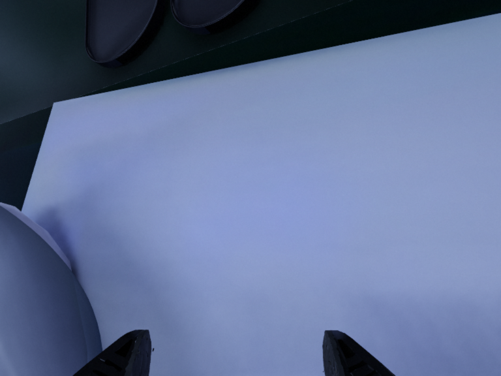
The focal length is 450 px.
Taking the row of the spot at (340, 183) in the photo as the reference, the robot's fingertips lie below it.
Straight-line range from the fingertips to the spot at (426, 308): 11.4 centimetres.
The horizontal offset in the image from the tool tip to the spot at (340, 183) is 5.0 centimetres right.
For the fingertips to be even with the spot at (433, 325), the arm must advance 4.6 centimetres.
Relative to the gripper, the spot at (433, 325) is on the right.
